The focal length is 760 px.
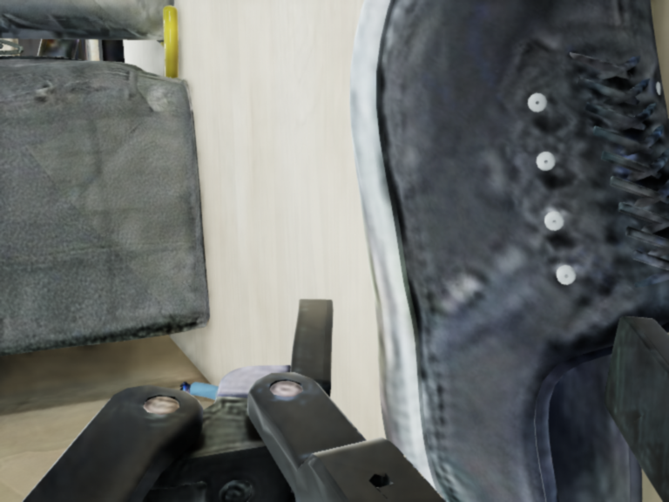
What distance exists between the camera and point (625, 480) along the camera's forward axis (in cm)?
25.1

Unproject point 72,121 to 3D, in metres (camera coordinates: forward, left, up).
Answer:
(0.654, 0.225, 0.111)

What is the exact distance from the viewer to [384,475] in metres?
0.090

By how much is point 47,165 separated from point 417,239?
0.503 metres

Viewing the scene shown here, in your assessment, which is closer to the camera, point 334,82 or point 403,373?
point 403,373

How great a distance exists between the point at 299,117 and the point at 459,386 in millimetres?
281

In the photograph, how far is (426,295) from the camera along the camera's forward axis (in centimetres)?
23.1

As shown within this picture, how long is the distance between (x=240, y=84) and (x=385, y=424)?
0.368 m

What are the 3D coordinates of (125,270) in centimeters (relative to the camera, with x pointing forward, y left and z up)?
(68.8, 18.9, -1.8)

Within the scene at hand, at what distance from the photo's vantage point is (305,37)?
459 millimetres

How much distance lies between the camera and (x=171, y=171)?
692 mm

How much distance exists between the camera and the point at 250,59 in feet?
1.797

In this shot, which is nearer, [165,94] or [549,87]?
[549,87]

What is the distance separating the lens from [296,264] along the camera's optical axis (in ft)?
1.674

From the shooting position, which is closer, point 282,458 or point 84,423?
point 282,458

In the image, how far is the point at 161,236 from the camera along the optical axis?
2.276 ft

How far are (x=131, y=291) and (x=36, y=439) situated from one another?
15.0 centimetres
